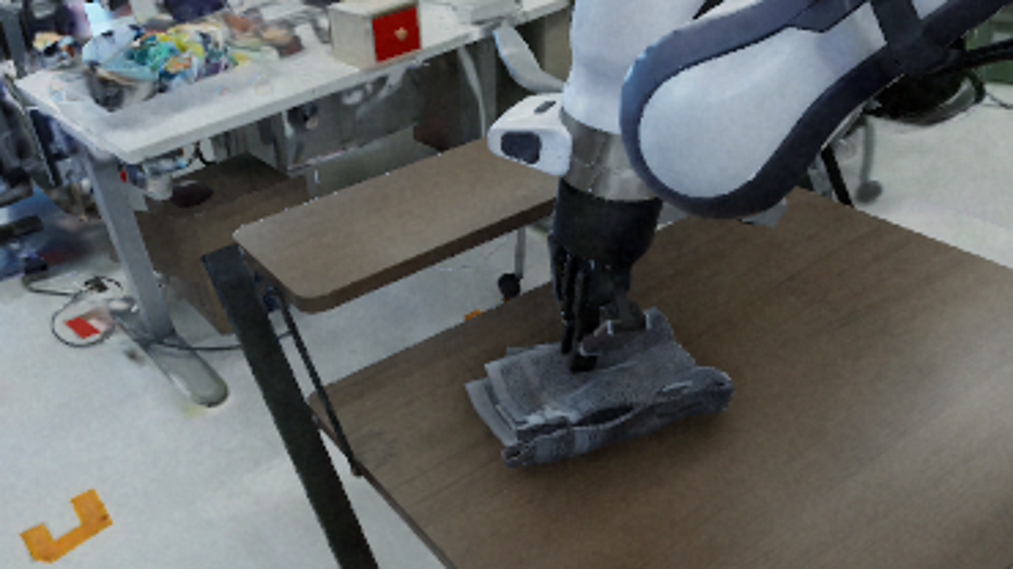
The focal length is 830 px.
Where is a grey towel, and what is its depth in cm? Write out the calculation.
Location: (568, 406)
Endpoints: (481, 419), (692, 359)
Size in pixels = sqrt((692 - 481)^2 + (419 - 359)^2) = 219 px
True size: about 18.1 cm
Depth = focal length * true size / size in pixels = 830 * 18.1 / 219 = 68.6 cm
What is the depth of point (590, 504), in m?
0.611
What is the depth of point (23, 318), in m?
2.203
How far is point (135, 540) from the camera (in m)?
1.556
